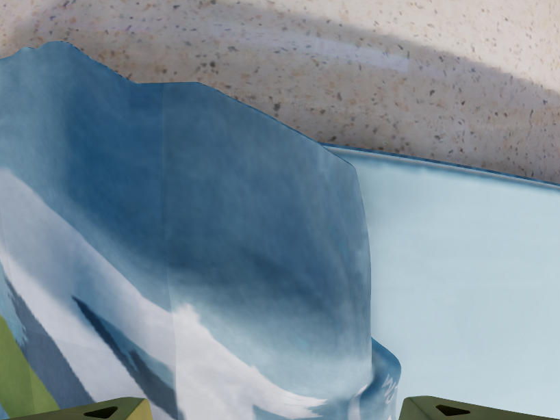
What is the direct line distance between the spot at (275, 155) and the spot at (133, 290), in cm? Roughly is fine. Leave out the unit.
5
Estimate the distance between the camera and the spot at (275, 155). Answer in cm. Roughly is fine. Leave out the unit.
10
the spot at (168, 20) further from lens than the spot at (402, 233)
Yep.
